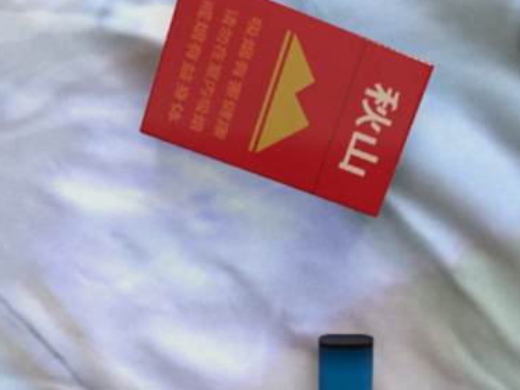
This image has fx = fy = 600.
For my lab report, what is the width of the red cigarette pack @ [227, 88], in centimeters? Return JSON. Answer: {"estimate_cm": 5}
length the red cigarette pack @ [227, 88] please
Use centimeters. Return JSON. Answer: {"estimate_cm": 9}
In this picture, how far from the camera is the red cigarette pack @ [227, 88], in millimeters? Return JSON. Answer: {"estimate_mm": 201}
